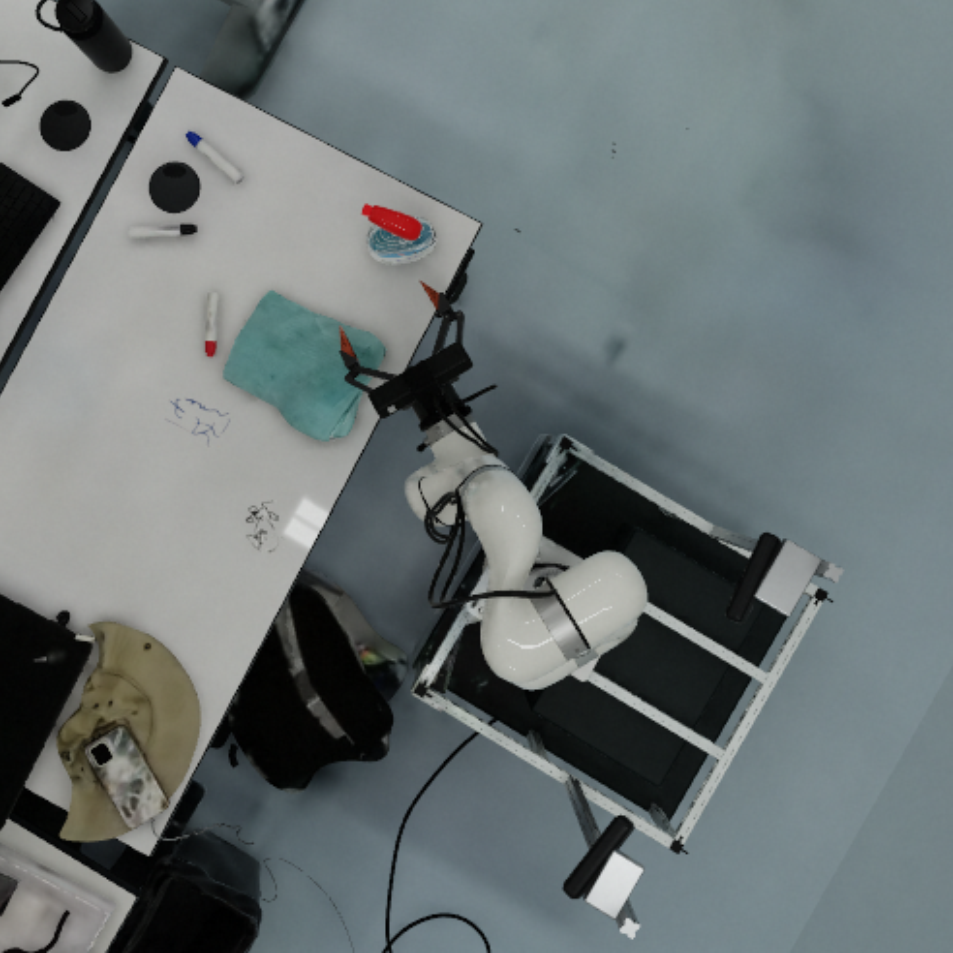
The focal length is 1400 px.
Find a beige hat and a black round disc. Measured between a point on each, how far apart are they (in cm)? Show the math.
Beige hat: pixel (159, 688), depth: about 237.4 cm
Black round disc: pixel (61, 124), depth: about 244.0 cm
Gap across the image: about 98.4 cm
Depth gap = 244.0 - 237.4 = 6.6 cm
Total distance = sqrt(gap across the image^2 + depth gap^2) = sqrt(98.4^2 + 6.6^2) = 98.6 cm
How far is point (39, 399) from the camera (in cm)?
242.1
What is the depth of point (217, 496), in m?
2.40
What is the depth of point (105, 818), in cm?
234.6
